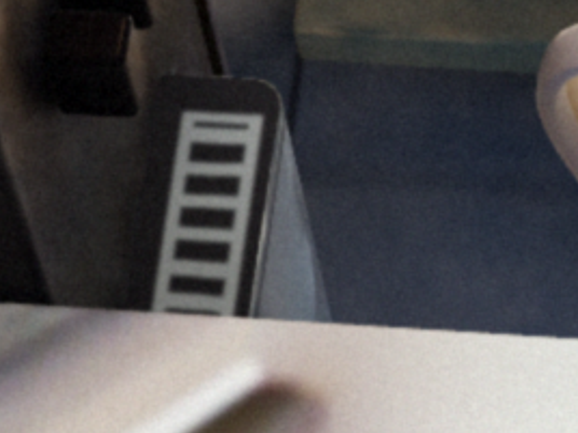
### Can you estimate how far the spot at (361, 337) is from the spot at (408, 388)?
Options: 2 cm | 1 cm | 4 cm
4 cm

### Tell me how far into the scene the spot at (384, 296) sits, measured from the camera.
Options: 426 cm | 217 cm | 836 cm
426 cm

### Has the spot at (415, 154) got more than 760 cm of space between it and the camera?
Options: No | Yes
No

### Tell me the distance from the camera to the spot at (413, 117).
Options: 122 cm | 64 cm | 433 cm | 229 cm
433 cm

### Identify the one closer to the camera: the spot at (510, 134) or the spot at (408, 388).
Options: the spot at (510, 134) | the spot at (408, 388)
the spot at (408, 388)

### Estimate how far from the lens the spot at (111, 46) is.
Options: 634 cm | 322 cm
322 cm

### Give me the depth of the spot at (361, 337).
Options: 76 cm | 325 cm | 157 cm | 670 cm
325 cm

